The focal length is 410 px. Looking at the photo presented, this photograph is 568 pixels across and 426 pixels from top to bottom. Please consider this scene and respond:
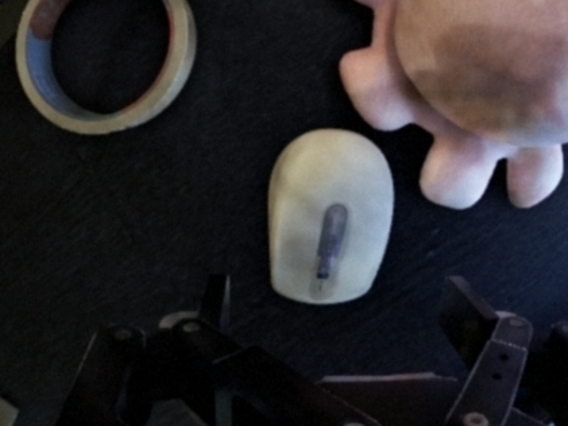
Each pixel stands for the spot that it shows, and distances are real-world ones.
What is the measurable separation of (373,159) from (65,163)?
0.166 m

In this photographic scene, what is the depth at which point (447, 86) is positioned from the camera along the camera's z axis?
15.2 cm

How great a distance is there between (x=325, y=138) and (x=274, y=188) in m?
0.034

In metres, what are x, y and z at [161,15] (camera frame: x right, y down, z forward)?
(-0.063, -0.103, 0.192)

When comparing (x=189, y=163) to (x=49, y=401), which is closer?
(x=189, y=163)

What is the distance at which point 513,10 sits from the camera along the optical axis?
0.115 m

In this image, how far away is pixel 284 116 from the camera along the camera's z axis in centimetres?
20.9

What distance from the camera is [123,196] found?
216 mm

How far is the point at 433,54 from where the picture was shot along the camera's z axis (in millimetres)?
147

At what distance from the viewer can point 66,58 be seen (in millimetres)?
195

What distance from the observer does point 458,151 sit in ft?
0.614

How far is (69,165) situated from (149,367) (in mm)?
154

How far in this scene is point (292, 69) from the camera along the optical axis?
203mm

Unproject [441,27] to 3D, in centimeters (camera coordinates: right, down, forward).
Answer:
(6.0, -6.9, 13.7)

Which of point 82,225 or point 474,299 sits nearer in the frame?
point 474,299

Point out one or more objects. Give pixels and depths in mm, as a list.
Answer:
- beige tape roll [33, 54]: 174 mm
- white computer mouse [315, 232]: 192 mm

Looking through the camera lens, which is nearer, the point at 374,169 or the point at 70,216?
the point at 374,169

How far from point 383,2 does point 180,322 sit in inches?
6.55
